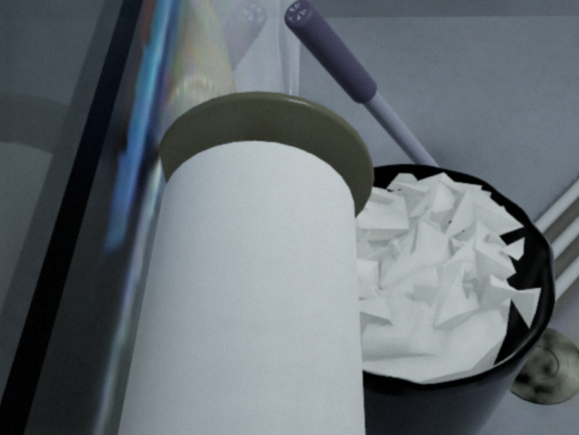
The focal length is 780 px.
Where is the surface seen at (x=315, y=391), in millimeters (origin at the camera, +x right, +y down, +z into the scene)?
(5, 33, 149)

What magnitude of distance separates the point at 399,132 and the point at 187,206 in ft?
2.49

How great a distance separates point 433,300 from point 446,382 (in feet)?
0.29

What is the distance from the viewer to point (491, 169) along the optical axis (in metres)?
1.16

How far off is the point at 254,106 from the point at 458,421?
0.59 m

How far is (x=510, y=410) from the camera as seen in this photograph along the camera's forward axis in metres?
0.90

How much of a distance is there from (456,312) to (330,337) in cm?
56.3

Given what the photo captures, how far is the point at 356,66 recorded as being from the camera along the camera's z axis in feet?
2.65

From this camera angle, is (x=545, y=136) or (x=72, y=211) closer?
(x=72, y=211)

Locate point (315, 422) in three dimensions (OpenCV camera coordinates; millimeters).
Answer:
(5, 38, 145)

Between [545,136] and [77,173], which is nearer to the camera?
[77,173]

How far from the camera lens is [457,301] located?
2.312 ft

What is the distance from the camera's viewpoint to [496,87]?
1.28 metres

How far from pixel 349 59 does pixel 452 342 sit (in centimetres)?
30.1

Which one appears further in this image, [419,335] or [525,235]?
[525,235]

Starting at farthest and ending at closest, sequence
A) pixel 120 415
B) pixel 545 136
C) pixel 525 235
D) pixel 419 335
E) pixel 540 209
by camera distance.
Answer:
1. pixel 545 136
2. pixel 540 209
3. pixel 525 235
4. pixel 419 335
5. pixel 120 415

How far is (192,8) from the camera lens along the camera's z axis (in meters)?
0.27

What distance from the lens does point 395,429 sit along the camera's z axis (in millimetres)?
722

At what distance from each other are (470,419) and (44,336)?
656 millimetres

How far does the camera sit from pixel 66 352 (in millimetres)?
138

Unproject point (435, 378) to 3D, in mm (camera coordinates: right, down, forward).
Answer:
(132, 144, 696)

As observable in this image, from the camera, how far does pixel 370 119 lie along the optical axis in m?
1.24

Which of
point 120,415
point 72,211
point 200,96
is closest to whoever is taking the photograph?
point 72,211
